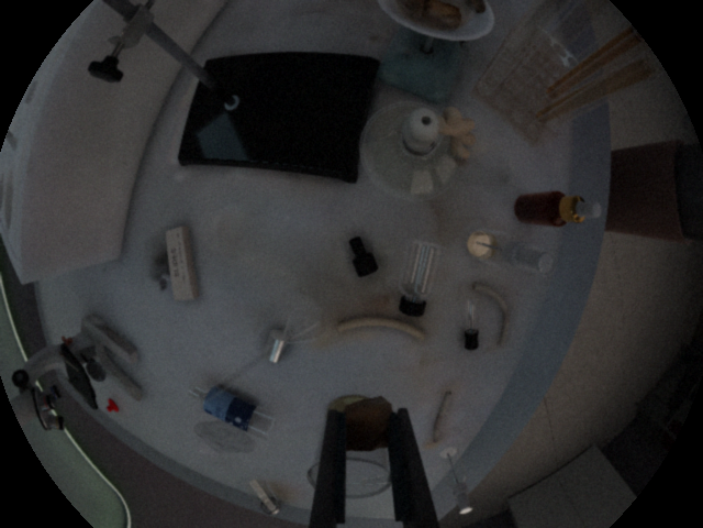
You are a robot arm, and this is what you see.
Question: What's the distance to the black dropper cap located at (365, 265) from the camera position?
Answer: About 20.9 cm.

Question: Of the black base stand located at (294, 92) and the empty clear test tube located at (524, 43), which has the smaller depth?
Answer: Pretty sure it's the empty clear test tube.

Question: Depth to the clear glass container located at (442, 163), please.
Answer: Its depth is about 15.5 cm.

Question: Estimate the camera's range to the off-white rounded stopper located at (421, 124).
Answer: About 11.3 cm.

Question: Between the clear glass container located at (442, 163) and the empty clear test tube located at (524, 43), how far is it?
Answer: Close to 11.8 cm.

